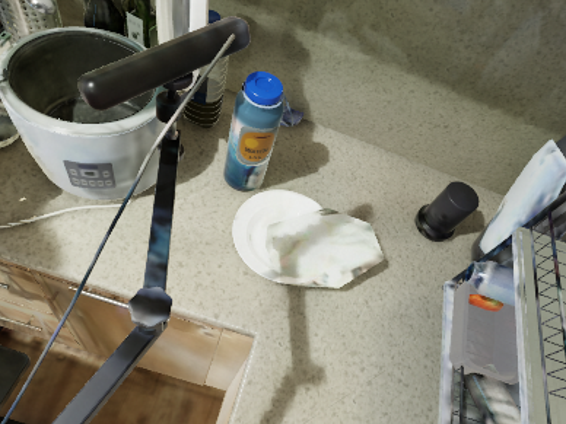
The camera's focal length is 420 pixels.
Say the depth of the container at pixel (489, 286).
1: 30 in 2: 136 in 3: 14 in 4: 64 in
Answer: 1
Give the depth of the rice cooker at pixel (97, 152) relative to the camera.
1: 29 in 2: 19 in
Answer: 1
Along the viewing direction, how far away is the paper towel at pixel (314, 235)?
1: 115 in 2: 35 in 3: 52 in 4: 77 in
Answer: 2
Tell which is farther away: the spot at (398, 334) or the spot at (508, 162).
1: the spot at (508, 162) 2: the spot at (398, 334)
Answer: 1
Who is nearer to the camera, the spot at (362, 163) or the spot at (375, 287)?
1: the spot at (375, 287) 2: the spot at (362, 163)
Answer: 1
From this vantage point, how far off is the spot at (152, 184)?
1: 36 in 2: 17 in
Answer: 1
